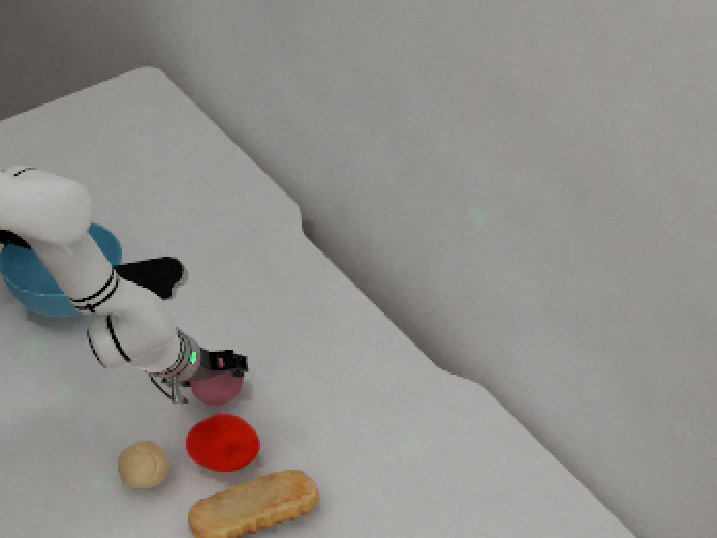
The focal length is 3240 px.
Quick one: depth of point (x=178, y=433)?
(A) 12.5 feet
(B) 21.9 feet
A
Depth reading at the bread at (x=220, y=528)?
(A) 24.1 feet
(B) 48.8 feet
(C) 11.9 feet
C
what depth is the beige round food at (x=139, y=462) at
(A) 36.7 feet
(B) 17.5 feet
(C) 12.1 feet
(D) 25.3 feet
C
